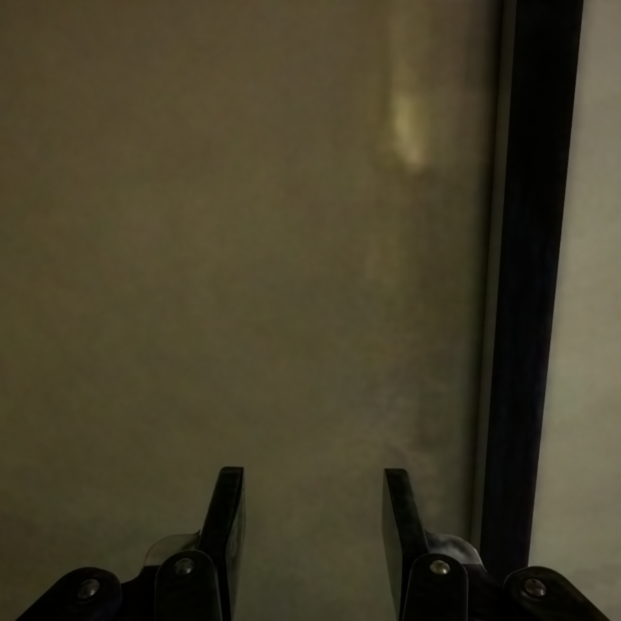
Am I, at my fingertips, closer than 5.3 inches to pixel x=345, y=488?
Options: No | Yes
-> Yes
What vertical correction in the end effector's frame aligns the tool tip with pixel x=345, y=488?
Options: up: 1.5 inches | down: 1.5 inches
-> down: 1.5 inches
